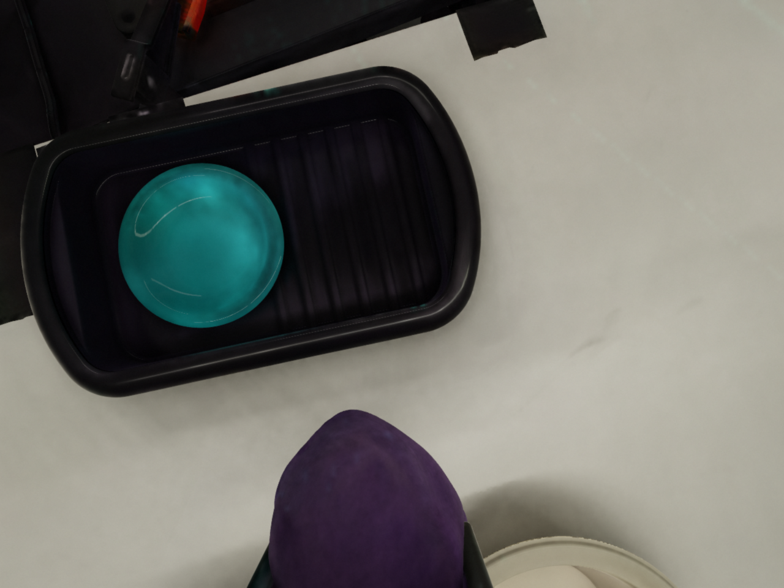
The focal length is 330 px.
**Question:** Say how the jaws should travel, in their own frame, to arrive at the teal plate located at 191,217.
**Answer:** left 120mm, then up 136mm, then forward 90mm

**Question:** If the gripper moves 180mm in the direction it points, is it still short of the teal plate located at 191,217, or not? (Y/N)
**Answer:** N

